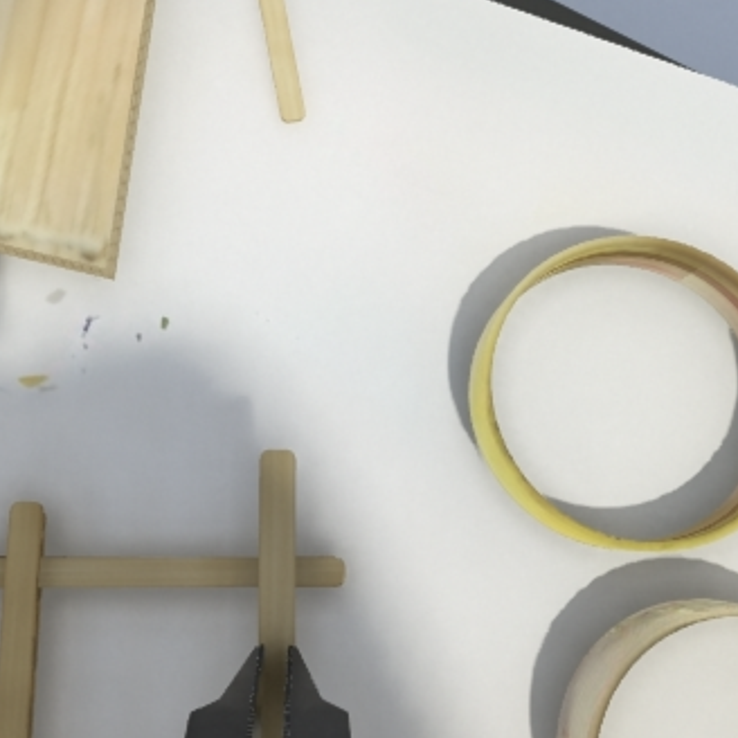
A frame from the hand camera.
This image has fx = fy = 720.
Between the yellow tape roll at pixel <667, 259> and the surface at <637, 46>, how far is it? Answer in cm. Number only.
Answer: 100.0
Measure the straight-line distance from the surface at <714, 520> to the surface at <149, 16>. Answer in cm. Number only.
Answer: 24.0
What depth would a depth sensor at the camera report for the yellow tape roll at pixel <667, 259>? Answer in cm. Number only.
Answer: 23.8
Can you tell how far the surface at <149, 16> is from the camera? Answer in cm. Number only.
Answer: 24.0
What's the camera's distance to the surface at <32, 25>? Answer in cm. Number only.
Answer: 22.8
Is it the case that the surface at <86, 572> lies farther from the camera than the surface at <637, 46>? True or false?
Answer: false
